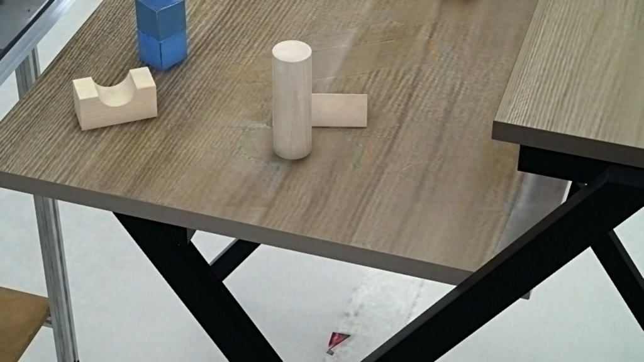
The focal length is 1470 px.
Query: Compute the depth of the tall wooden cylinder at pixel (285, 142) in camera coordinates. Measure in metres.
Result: 1.116 m
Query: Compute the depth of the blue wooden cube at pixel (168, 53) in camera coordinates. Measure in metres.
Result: 1.216 m
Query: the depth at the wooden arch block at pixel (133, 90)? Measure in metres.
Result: 1.154 m
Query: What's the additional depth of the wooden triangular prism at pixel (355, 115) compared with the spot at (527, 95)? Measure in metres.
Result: 0.190 m
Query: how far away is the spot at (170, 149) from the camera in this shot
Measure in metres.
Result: 1.136 m
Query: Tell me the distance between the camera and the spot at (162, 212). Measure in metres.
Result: 1.085 m
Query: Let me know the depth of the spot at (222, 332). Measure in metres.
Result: 1.142 m
